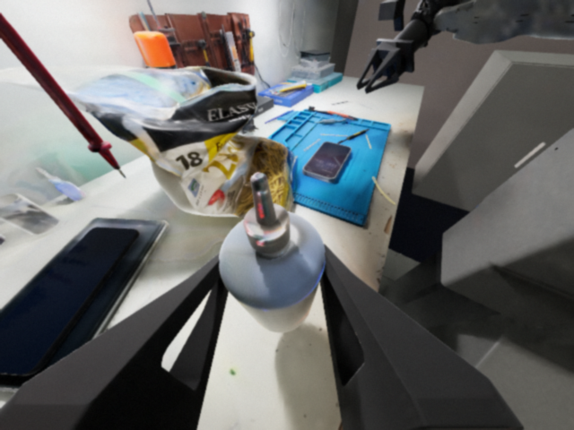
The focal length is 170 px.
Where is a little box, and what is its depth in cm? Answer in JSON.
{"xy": [314, 57], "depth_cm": 73.9}
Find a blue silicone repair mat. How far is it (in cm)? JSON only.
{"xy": [297, 133], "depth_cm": 50.1}
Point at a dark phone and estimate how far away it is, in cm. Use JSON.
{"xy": [101, 253], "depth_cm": 23.3}
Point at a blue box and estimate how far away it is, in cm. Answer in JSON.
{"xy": [286, 96], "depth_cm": 64.0}
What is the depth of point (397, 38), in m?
0.384
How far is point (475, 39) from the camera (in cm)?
37.8
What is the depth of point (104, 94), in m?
0.205
